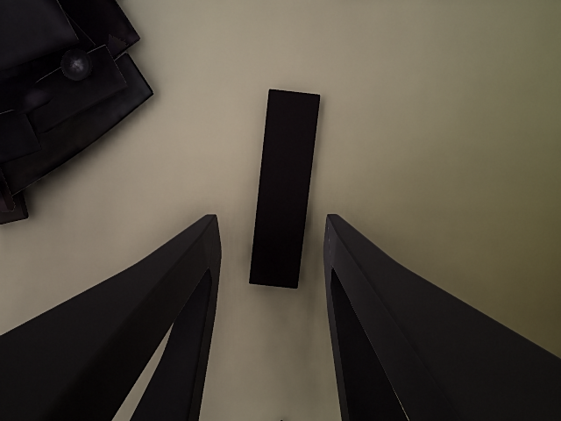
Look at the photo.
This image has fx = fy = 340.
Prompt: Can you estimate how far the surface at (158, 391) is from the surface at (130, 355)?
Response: approx. 34 millimetres

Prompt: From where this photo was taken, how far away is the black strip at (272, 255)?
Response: approx. 102 millimetres

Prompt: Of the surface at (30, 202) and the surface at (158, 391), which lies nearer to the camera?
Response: the surface at (158, 391)

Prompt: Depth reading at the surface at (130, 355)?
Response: approx. 42 millimetres

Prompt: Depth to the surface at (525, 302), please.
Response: approx. 105 millimetres

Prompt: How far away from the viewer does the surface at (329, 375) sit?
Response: approx. 108 millimetres

